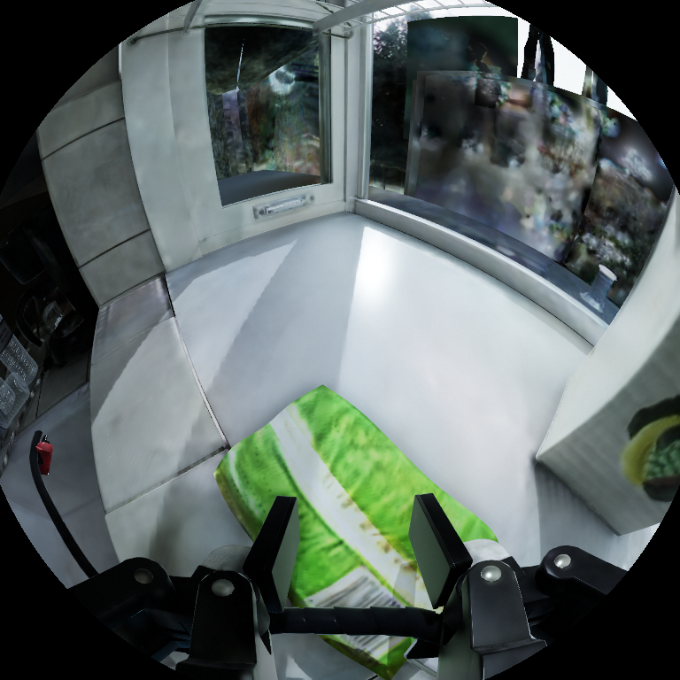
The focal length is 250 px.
(1) Is pixel column 587, row 485 more distant from the camera than 3 centimetres? Write 1 for yes and 0 for no.
Solution: 1
(2) Seen from the camera, which is farther off, pixel column 425, row 518 or pixel column 384, row 438?
Solution: Pixel column 384, row 438.
(3) Check whether pixel column 312, row 430 lies at a greater depth than pixel column 401, row 492. Write 1 for yes and 0 for no.
Solution: 1
